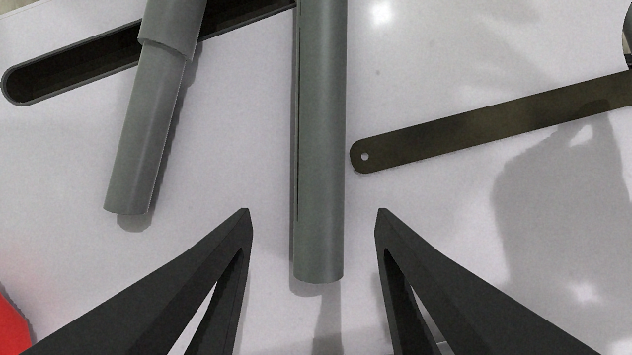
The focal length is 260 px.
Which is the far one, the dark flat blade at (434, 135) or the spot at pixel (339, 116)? The dark flat blade at (434, 135)
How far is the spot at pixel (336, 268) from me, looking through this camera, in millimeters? 131 millimeters
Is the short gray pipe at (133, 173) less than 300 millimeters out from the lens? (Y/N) Y
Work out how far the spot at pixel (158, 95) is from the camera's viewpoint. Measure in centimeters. 13.6 centimeters
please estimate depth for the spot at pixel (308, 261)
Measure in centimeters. 12.8 centimeters
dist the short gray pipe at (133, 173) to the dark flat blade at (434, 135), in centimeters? 16.9 centimeters
